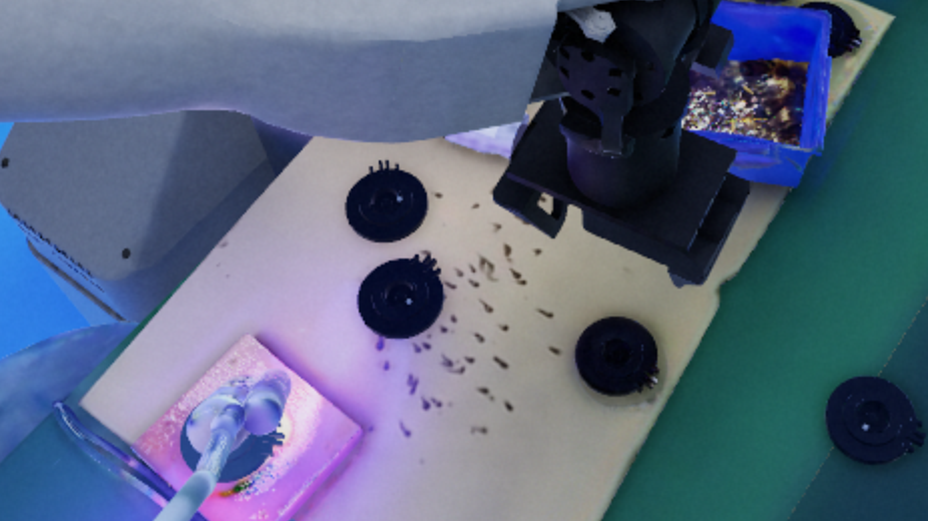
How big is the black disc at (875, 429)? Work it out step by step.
Real span ≈ 5.4 cm
Edges: (850, 378), (891, 461)
Apparent span = √((891 − 850)² + (461 − 378)²) = 93 px
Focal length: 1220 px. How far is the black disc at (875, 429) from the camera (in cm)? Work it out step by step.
Distance from the camera = focal length × real span ÷ apparent span = 1220 × 5.4 ÷ 93 = 70.8 cm
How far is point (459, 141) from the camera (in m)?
0.836
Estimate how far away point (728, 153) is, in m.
0.638
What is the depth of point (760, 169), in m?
0.814
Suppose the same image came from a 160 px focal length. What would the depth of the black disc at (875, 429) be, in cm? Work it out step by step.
Distance from the camera = focal length × real span ÷ apparent span = 160 × 5.4 ÷ 93 = 9.3 cm
